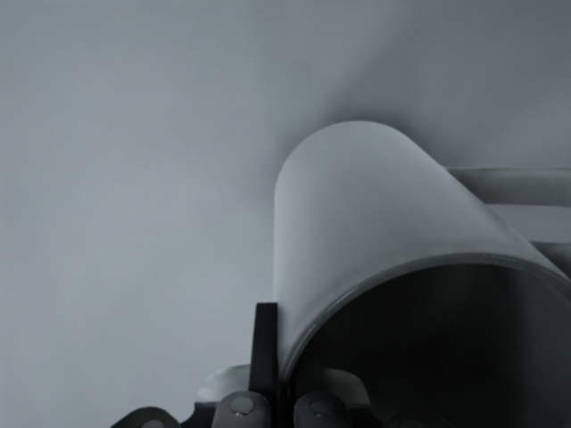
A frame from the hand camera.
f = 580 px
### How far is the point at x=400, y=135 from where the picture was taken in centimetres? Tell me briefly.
The point at x=400, y=135 is at a depth of 23.2cm.

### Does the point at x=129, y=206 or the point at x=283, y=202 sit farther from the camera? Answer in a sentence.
Between the point at x=283, y=202 and the point at x=129, y=206, the one that lies farther from the camera is the point at x=129, y=206.

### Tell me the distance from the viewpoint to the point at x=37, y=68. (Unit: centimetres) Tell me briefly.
The point at x=37, y=68 appears at a camera distance of 25.0cm.

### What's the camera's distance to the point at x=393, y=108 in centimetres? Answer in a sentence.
In this image, the depth of the point at x=393, y=108 is roughly 26.6cm.

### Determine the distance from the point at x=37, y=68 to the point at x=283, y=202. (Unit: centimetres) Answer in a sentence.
The direct distance between the point at x=37, y=68 and the point at x=283, y=202 works out to 12.6cm.

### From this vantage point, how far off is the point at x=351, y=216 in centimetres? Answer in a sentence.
Along the camera's viewing axis, the point at x=351, y=216 is 15.8cm out.

